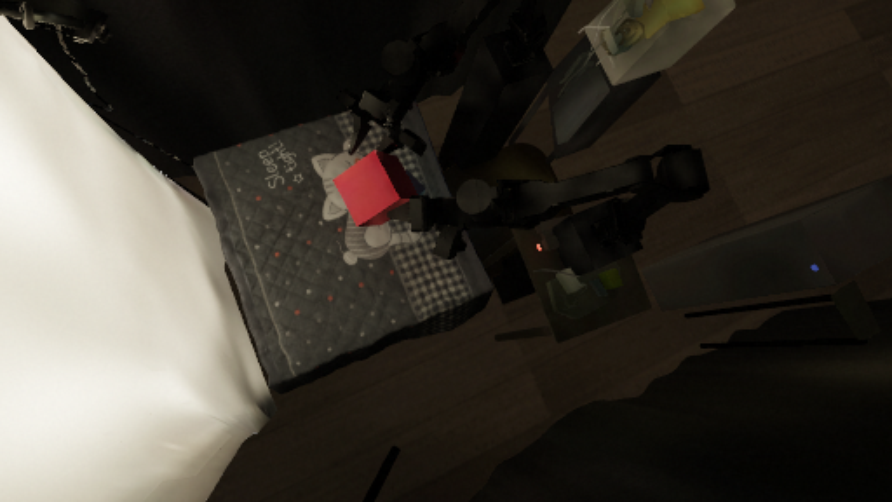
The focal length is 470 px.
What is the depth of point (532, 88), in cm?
123.8
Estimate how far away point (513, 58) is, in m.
1.15
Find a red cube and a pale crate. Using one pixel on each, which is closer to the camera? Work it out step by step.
Red cube: pixel (377, 187), depth ≈ 83.8 cm
Pale crate: pixel (678, 35), depth ≈ 108.1 cm
Depths: 83.8 < 108.1
Answer: red cube
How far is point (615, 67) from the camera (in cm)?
119.5
